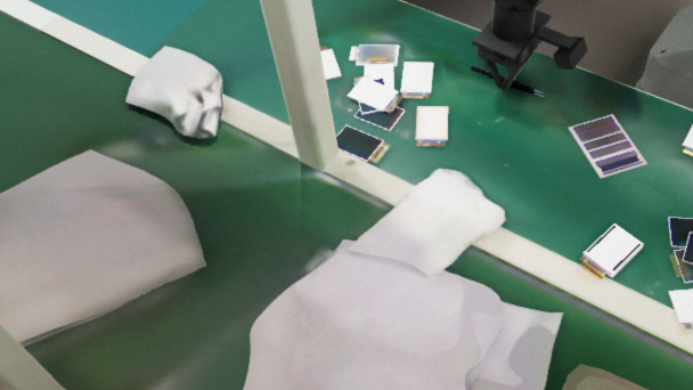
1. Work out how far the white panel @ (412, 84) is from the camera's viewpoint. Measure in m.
1.163 metres.
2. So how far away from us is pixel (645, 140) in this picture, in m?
1.059 metres.
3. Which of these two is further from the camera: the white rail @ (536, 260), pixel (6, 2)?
Pixel (6, 2).
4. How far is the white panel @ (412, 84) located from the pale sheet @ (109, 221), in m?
0.472 metres.
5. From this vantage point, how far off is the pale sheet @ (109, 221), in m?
1.033 metres.
